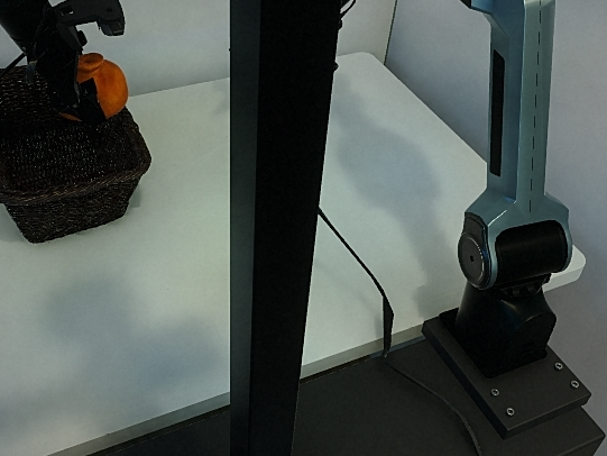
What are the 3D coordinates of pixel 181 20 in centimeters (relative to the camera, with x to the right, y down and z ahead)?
(-19.4, -32.7, 113.2)

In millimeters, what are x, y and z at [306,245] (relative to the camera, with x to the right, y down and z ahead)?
(2, 9, 382)

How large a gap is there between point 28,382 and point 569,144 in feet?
2.49

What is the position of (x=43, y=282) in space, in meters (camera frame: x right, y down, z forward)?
(-0.314, 0.065, 0.856)

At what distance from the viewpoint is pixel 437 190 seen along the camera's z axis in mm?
1037

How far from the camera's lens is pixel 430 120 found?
116.8 cm

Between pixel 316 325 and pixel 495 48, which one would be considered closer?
pixel 495 48

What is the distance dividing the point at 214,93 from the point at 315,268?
42.4cm

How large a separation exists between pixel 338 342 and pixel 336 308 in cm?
5.1

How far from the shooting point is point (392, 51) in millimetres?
1347

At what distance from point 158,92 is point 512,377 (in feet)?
2.38

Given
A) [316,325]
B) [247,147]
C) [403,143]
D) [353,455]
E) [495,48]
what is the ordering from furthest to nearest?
1. [403,143]
2. [316,325]
3. [353,455]
4. [495,48]
5. [247,147]

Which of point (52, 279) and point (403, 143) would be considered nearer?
point (52, 279)

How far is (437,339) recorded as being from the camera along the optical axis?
2.605 feet

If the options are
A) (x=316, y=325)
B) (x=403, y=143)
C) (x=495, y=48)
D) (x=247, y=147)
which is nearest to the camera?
(x=247, y=147)

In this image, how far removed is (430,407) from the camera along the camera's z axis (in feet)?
2.46

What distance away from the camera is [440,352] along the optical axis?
79.4 centimetres

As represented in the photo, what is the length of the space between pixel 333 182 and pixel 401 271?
18.9 cm

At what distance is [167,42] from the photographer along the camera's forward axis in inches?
45.07

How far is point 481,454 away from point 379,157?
50.1 centimetres

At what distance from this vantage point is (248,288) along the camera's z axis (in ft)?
1.29

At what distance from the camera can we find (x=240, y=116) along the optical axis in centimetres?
33.3

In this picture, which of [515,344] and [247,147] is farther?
[515,344]
